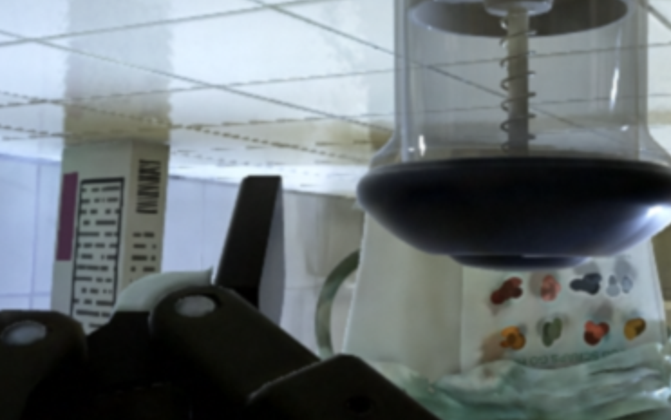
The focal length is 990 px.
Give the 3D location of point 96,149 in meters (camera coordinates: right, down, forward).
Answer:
(-0.174, -0.044, 0.723)

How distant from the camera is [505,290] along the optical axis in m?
0.65

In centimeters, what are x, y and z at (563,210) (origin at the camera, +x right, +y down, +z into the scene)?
(3.5, 0.0, 15.3)

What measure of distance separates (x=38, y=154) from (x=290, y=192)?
0.42 meters

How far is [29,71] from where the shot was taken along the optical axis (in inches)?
17.34

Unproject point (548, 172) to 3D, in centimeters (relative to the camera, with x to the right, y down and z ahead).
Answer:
(3.2, -0.6, 15.1)

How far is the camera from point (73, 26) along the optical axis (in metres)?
0.35

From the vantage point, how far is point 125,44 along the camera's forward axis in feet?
1.24

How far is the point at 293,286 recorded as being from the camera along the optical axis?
1197 millimetres

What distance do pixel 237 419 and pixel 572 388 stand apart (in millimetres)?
586

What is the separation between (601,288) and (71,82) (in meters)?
0.40

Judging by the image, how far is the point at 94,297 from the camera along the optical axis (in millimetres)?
710

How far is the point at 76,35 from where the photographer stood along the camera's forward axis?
14.40 inches

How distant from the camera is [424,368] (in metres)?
0.64

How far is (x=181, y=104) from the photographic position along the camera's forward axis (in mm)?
527

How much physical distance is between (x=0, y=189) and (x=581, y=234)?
74.0 centimetres
